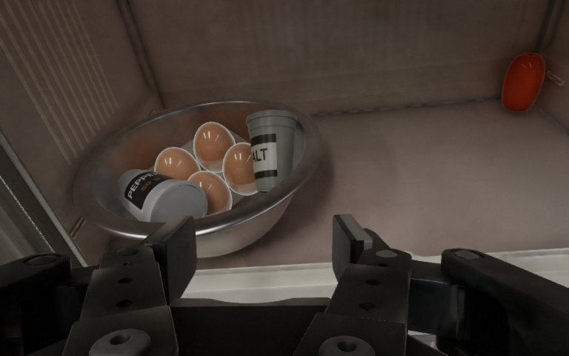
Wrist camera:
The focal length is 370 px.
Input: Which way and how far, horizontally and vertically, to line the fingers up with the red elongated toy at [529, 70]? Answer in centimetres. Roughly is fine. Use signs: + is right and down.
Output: 26, -10
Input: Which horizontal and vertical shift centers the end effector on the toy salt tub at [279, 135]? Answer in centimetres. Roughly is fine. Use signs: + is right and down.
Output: 0, -3
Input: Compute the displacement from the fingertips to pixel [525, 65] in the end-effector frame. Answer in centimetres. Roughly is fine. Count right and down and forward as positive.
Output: 26, -10, 26
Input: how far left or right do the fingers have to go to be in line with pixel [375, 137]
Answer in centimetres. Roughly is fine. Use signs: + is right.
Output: 11
